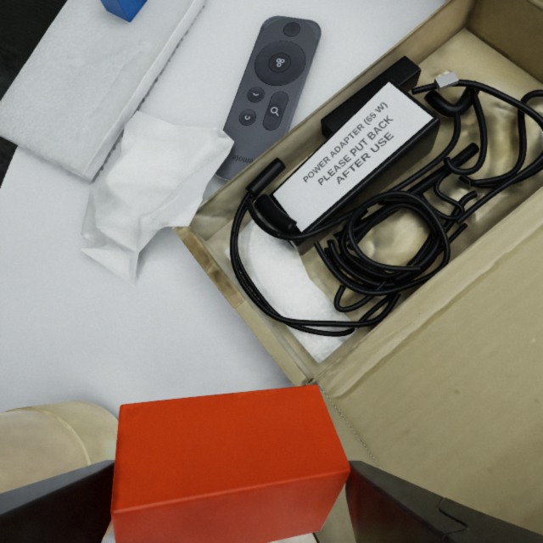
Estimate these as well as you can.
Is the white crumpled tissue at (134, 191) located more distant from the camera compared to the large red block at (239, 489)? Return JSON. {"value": true}
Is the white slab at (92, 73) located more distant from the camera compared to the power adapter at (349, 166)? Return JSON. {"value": true}
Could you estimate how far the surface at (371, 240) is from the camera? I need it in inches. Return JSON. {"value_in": 11}
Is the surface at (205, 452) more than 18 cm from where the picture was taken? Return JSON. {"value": false}
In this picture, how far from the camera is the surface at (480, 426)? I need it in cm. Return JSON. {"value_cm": 17}
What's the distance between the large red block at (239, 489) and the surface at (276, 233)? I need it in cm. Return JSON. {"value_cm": 17}
